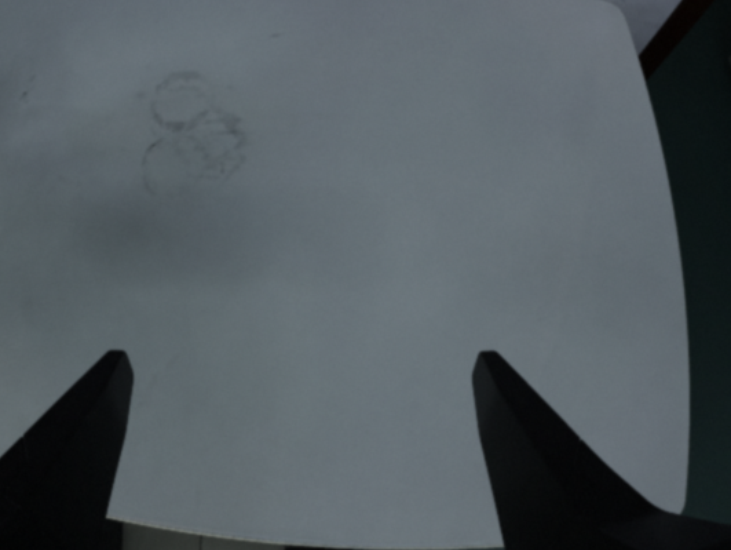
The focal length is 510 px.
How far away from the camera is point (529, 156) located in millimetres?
460

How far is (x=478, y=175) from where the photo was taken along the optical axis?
0.450 meters

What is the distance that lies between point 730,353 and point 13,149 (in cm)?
169.4

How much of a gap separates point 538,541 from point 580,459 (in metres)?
0.019

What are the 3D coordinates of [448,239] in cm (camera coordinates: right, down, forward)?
(7.1, -3.0, 43.2)

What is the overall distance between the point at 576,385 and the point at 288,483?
0.252 metres

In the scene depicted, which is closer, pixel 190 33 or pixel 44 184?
pixel 44 184

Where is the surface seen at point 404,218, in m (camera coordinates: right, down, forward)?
(0.033, -0.048, 0.433)

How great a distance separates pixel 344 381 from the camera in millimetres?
395

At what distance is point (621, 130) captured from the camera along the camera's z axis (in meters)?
0.480

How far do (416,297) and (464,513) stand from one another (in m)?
0.182

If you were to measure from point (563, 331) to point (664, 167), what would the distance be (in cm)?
22.4

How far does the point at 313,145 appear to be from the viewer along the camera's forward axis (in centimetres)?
44.3

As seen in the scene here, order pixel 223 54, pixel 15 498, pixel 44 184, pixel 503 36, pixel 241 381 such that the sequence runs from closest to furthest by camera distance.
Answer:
pixel 15 498
pixel 241 381
pixel 44 184
pixel 223 54
pixel 503 36

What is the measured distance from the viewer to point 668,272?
0.445 meters

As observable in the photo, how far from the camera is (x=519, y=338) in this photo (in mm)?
416

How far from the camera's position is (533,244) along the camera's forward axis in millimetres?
438

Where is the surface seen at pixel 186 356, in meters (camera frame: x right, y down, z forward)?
(-0.142, 0.066, 0.388)

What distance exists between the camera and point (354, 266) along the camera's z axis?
41.9 centimetres

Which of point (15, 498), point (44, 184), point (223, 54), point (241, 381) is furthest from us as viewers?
point (223, 54)

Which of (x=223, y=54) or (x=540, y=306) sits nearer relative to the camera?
(x=540, y=306)

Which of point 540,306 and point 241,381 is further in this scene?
point 540,306

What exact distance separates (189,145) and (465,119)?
25.9cm
